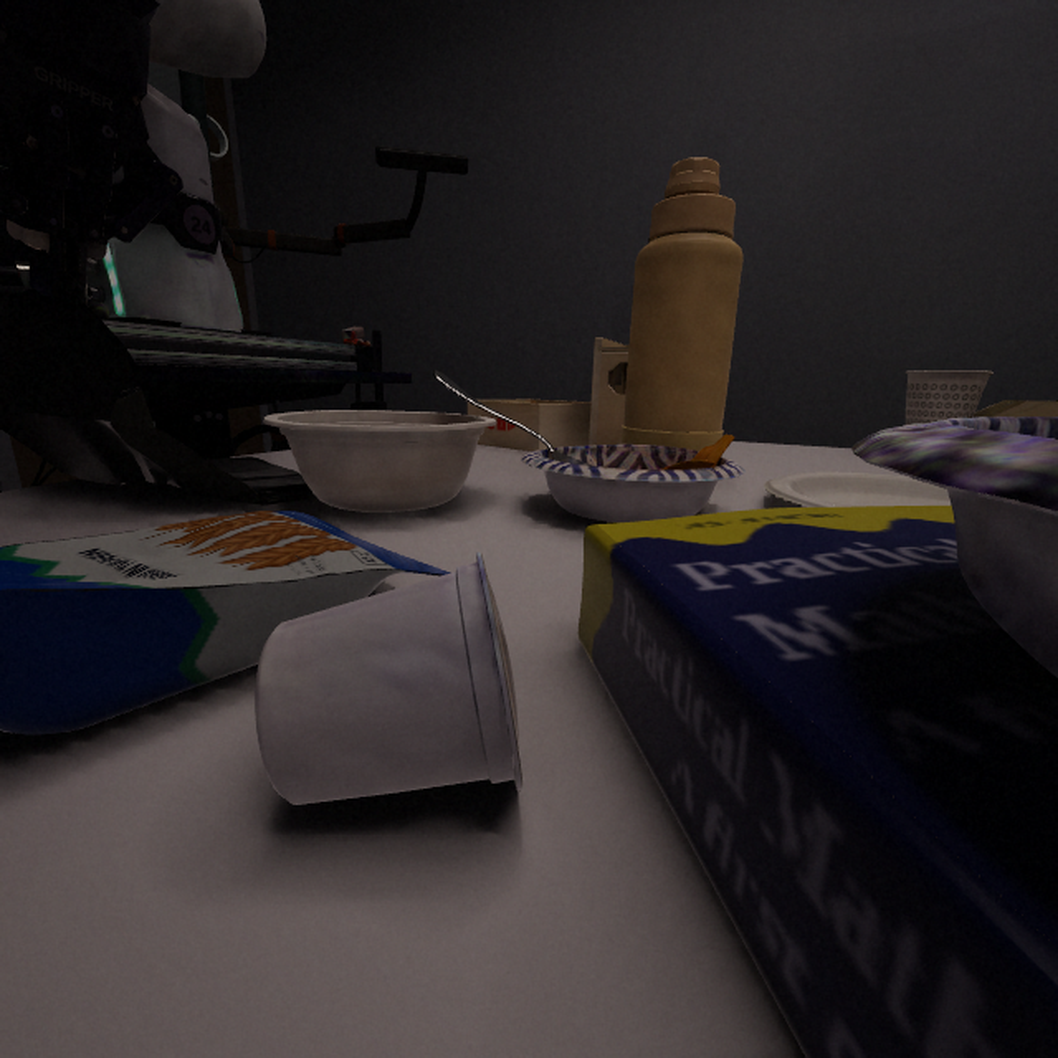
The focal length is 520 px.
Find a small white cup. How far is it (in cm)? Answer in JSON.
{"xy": [450, 698], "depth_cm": 9.3}
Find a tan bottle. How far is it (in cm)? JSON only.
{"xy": [673, 306], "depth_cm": 42.6}
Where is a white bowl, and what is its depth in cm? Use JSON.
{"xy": [347, 476], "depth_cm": 32.1}
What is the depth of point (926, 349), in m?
1.580
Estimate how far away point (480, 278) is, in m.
2.038
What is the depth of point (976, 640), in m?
0.091
